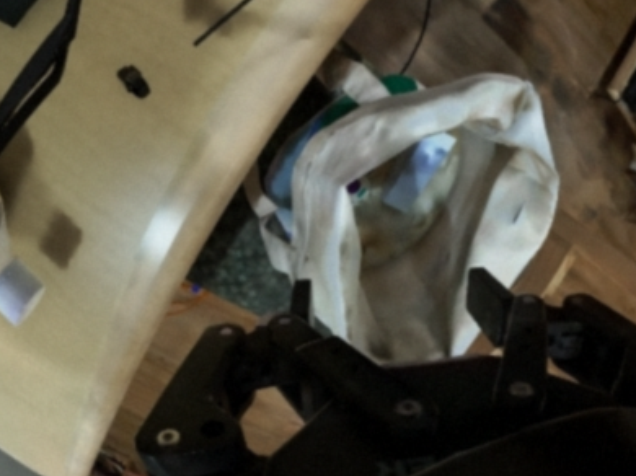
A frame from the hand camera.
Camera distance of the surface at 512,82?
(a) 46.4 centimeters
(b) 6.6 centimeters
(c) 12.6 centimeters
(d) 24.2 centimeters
d

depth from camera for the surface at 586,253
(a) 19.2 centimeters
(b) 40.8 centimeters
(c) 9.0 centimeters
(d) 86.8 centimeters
b

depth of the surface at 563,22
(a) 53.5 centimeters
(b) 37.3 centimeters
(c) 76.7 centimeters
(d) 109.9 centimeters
c

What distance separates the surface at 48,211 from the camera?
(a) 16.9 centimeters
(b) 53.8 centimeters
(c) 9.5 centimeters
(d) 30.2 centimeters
a

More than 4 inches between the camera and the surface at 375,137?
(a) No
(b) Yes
b

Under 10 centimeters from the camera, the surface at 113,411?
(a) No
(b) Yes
a

